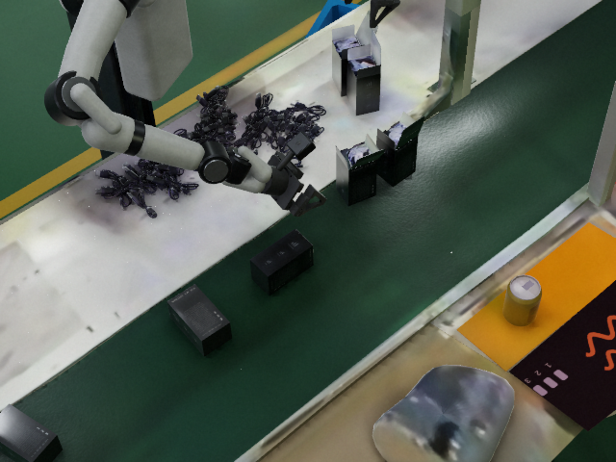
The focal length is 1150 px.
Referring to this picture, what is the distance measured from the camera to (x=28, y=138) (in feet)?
11.83

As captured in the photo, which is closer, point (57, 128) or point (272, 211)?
point (272, 211)

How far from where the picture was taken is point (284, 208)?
222.0 centimetres

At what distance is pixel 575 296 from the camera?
7.449ft

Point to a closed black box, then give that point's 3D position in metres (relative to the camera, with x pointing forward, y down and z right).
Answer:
(195,304), at (2.217, 0.142, -0.217)

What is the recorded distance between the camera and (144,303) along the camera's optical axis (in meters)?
2.29

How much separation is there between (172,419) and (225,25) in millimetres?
2064

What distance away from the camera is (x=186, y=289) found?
7.582ft

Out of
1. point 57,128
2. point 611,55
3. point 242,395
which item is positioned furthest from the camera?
point 57,128

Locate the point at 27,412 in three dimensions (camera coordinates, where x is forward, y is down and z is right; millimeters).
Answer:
(2146, 339, -524)

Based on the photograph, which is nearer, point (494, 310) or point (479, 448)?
point (479, 448)

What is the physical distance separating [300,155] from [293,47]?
618 mm

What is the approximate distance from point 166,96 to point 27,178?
0.53 m

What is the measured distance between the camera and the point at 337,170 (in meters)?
2.41

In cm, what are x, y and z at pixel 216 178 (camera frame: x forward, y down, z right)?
(212.2, -9.7, -17.0)

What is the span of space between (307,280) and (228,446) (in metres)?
0.40

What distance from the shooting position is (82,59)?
200.0 cm

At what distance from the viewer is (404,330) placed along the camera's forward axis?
2.22 metres
